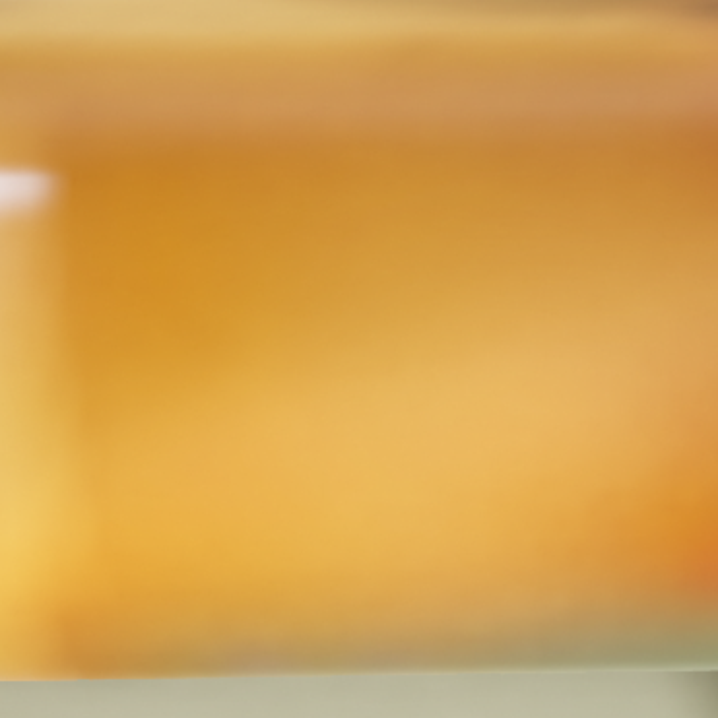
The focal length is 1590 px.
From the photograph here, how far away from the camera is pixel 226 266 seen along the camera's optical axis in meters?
0.08

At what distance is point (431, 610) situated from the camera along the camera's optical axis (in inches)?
3.63

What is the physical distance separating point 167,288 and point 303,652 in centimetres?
2.4

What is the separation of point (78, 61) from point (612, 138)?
0.03 meters

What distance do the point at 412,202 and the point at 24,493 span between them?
2.8 cm

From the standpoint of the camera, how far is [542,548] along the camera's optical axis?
3.54 inches

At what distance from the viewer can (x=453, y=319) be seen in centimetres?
8.3

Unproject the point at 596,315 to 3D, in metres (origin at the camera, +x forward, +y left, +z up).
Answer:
(0.083, -0.012, 0.002)

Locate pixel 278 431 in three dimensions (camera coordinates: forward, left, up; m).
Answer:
(0.087, 0.004, -0.004)

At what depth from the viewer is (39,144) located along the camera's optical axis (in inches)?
3.19

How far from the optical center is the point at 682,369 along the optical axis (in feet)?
0.28

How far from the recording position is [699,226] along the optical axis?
8.0 cm

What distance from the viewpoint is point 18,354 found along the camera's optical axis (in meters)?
0.09
